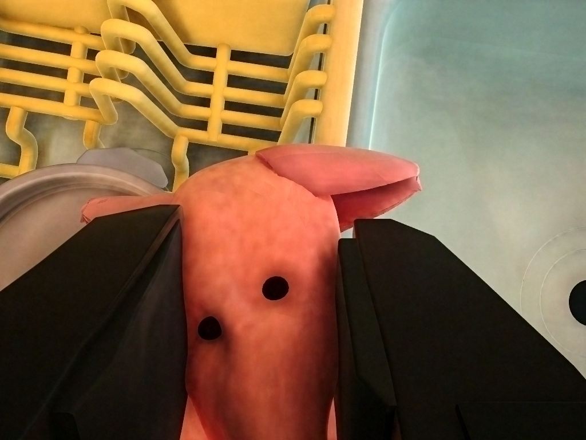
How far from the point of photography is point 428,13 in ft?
0.534

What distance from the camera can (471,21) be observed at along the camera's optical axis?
0.166 metres

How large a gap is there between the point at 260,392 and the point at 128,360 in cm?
1.7

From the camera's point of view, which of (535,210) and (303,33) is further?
(535,210)

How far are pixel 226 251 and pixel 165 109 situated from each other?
13.4 cm

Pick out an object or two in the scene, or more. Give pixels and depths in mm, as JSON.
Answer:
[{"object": "yellow dish rack", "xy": [46, 22], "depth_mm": 163}]

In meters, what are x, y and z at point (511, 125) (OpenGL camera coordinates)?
(0.086, 0.037, -0.195)

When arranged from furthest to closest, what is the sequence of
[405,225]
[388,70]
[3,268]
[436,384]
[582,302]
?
1. [582,302]
2. [388,70]
3. [3,268]
4. [405,225]
5. [436,384]

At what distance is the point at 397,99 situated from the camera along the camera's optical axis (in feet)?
0.623

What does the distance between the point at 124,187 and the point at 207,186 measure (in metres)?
0.056

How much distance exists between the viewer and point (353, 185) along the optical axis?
7.4 cm

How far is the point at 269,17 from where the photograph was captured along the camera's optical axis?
0.155 meters

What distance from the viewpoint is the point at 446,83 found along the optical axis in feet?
0.626

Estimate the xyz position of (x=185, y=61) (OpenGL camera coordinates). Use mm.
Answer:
(-36, 53, -165)

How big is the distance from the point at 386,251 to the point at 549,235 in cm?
15.9

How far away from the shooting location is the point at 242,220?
0.069 meters

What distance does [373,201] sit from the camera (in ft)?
0.278
